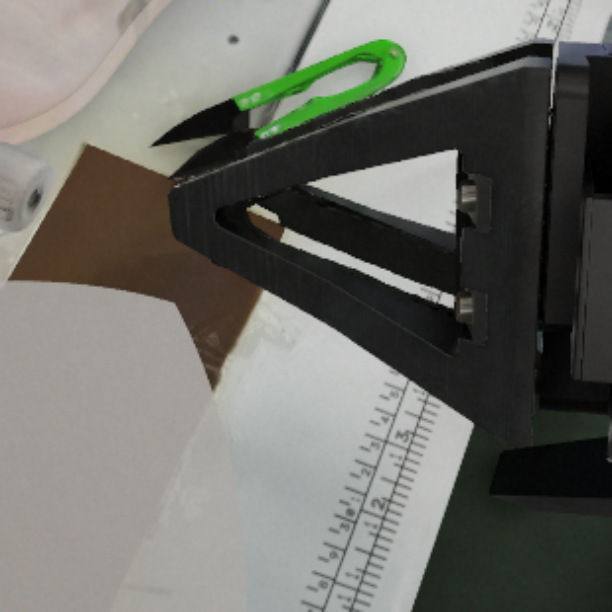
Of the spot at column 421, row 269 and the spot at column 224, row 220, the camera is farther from the spot at column 421, row 269.
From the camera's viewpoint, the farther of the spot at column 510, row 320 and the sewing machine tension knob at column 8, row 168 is the sewing machine tension knob at column 8, row 168.
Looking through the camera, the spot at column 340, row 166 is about 0.16 metres away.
